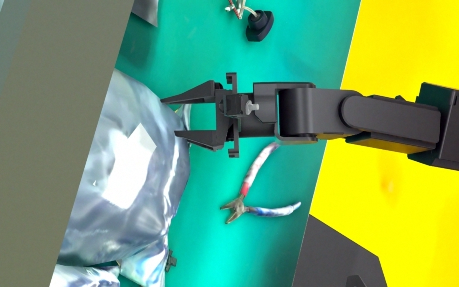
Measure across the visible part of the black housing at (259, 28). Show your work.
Real size ~ 4.4 cm
Opposite edges: (257, 41), (262, 10)
Apparent size = sqrt((262 - 257)**2 + (41 - 10)**2) = 31 px
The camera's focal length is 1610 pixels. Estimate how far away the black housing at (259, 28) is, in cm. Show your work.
Depth = focal length * real size / apparent size = 1610 * 4.4 / 31 = 228.5 cm
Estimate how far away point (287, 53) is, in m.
2.26
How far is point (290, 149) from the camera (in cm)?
224.8
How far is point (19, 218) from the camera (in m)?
0.77
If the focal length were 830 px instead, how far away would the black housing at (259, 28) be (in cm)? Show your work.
Depth = focal length * real size / apparent size = 830 * 4.4 / 31 = 117.8 cm
